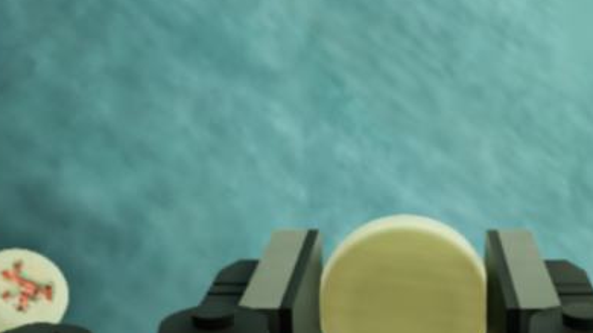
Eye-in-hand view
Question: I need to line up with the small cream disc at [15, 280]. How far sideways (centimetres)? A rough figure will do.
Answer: left by 11 centimetres

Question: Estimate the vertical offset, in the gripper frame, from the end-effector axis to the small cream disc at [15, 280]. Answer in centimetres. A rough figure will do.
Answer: down by 4 centimetres

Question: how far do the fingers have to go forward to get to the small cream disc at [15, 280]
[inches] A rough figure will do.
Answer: 5 inches

